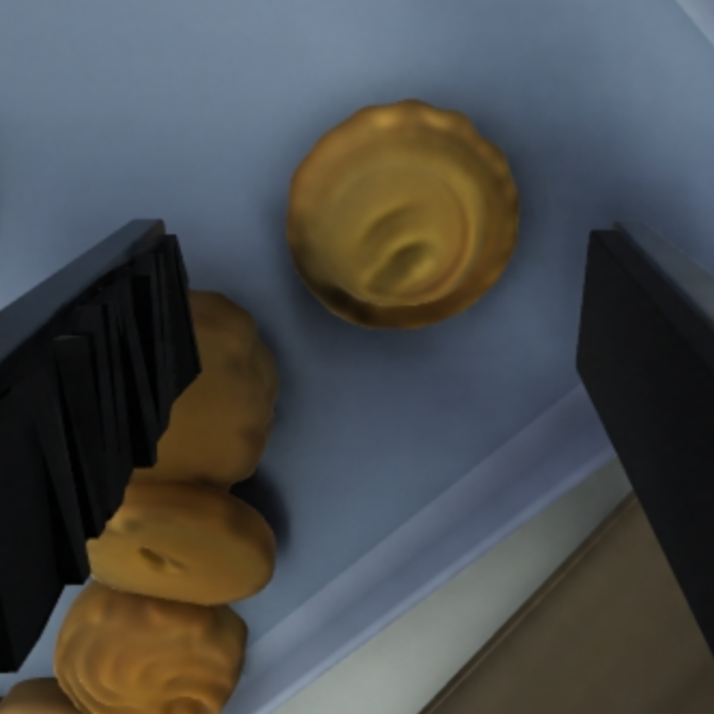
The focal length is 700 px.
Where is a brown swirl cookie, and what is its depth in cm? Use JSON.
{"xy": [134, 680], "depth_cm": 14.9}
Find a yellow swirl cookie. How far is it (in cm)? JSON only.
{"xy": [433, 209], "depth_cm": 11.3}
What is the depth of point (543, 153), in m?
0.123
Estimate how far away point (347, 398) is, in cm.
14.1
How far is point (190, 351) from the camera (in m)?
0.086
